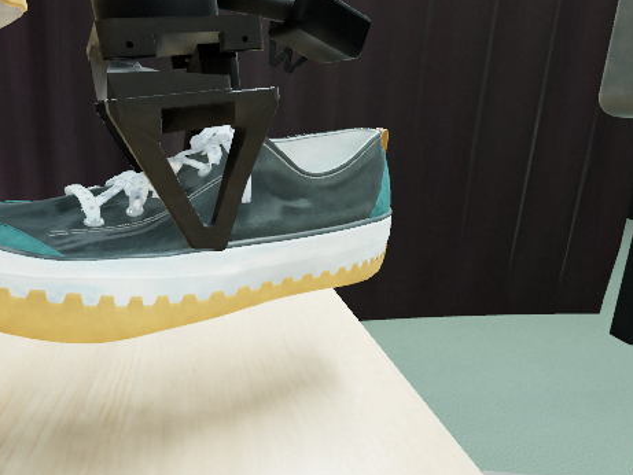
> Is it more than 30 cm from the camera to the spot at x=18, y=213? True or false?
False.
> Depth of the spot at x=326, y=205 from the viewer? (Unit: cm) A rough figure will do. Tell me briefly.
Relative to the camera, the spot at x=326, y=205 sits at a depth of 24 cm.
> Depth of the spot at x=56, y=335 from the viewer? (Unit: cm) A rough figure will do. Tell me briefly.
The estimated depth of the spot at x=56, y=335 from the camera is 17 cm.
> Say the depth of the spot at x=234, y=69. (Unit: cm) A rough figure will do. Tell me briefly.
The spot at x=234, y=69 is at a depth of 20 cm.
